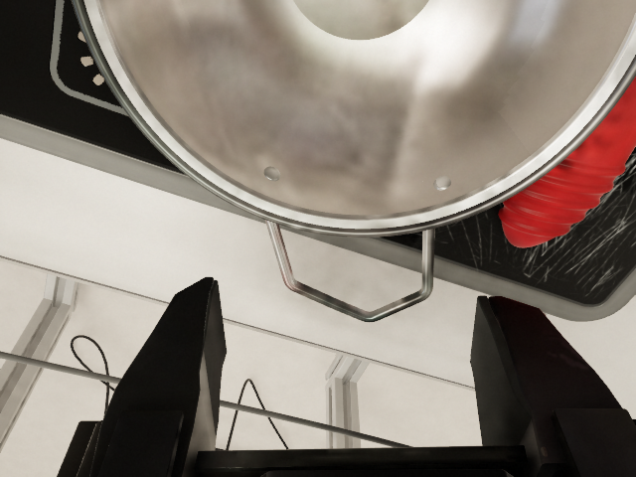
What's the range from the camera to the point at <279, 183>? 12.1 cm
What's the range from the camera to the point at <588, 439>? 8.8 cm
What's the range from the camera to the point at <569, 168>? 12.8 cm
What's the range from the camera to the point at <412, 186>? 12.3 cm
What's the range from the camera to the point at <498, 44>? 11.9 cm
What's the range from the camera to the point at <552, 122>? 11.1 cm
